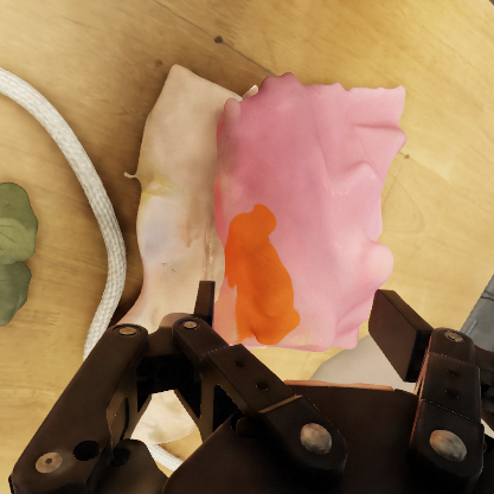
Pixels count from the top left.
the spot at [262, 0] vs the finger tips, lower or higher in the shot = Higher.
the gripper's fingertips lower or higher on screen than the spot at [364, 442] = Higher.
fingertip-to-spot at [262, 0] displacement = Left 0.7 centimetres, up 15.4 centimetres, forward 16.6 centimetres.
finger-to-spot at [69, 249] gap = 18.4 centimetres.
